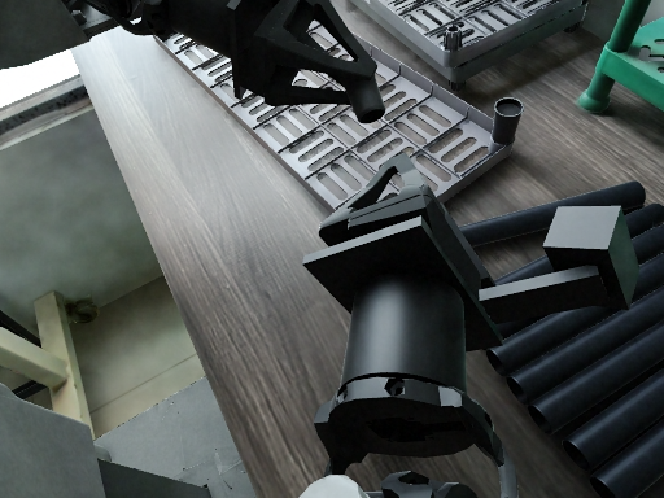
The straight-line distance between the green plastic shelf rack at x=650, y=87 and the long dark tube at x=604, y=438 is 33.1 centimeters.
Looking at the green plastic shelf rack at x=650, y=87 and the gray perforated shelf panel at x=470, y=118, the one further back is the gray perforated shelf panel.
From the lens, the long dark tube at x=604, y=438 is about 31.6 centimeters away.
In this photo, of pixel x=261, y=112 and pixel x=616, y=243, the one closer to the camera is pixel x=616, y=243.
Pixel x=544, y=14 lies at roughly 53.3 centimeters from the camera.
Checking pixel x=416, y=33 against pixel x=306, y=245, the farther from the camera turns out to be pixel x=416, y=33.
